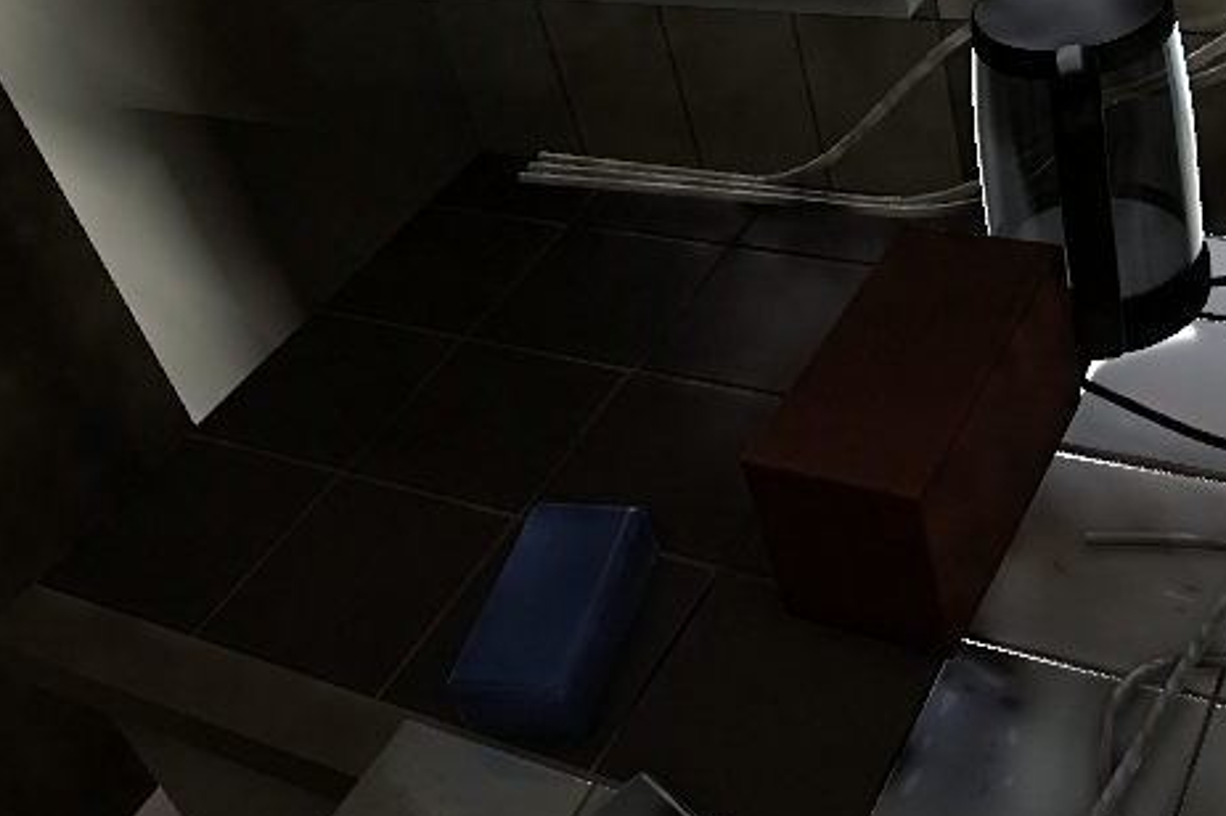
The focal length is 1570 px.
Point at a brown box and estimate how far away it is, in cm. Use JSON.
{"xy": [851, 502], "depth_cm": 84.5}
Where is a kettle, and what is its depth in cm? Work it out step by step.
Location: (1129, 154)
Edges: (979, 165), (1193, 144)
Size in the image = √((1193 - 979)² + (165 - 144)²) = 215 px
True size ≈ 13.8 cm
Depth = focal length × true size / size in the image = 1570 × 13.8 / 215 = 100.8 cm
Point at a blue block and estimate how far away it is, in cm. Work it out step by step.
Location: (536, 642)
Edges: (507, 733), (598, 503)
Size in the image = √((598 - 507)² + (733 - 503)²) = 247 px
True size ≈ 15.1 cm
Depth = focal length × true size / size in the image = 1570 × 15.1 / 247 = 96.0 cm
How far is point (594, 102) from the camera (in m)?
1.37
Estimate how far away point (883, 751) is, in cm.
85.4
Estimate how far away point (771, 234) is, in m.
1.27
